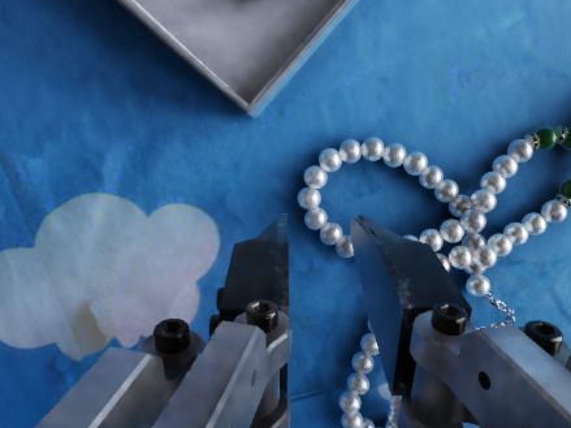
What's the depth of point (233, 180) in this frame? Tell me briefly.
0.160 metres.
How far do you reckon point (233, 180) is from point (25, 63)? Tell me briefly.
approx 0.080 metres
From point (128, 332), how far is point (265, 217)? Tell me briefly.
0.068 metres or so.
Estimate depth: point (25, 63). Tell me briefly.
Looks like 0.154 metres.
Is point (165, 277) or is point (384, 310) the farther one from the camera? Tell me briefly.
Point (165, 277).
